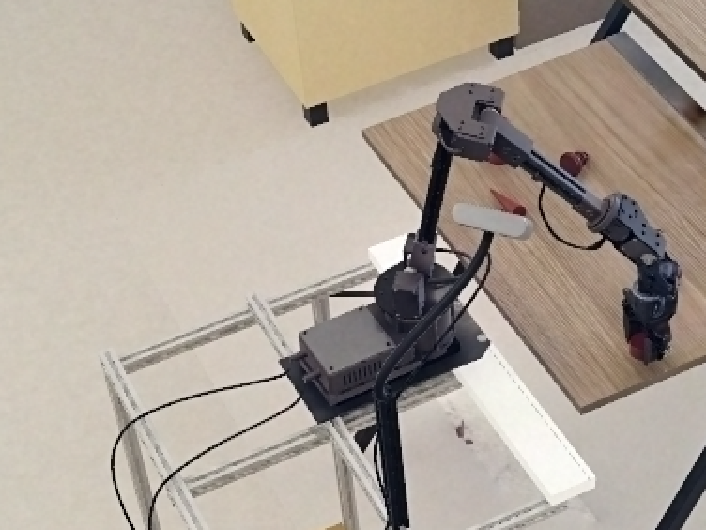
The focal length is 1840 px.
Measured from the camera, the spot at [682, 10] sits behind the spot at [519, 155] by 0.5 m.
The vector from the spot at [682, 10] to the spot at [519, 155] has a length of 0.6 m.
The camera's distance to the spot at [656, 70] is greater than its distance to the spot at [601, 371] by 0.4 m.
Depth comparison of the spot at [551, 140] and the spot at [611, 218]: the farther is the spot at [551, 140].
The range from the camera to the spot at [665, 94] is 2.7 m.
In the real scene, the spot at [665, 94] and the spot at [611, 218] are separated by 0.6 m, point to point.
